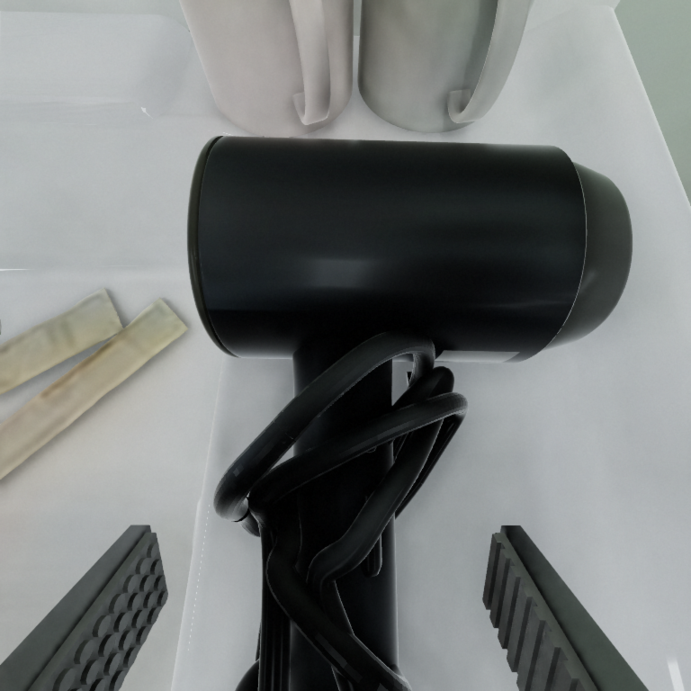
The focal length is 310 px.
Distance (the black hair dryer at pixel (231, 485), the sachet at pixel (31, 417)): 296 mm
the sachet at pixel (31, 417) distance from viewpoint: 245 mm
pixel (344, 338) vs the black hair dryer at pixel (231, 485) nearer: the black hair dryer at pixel (231, 485)
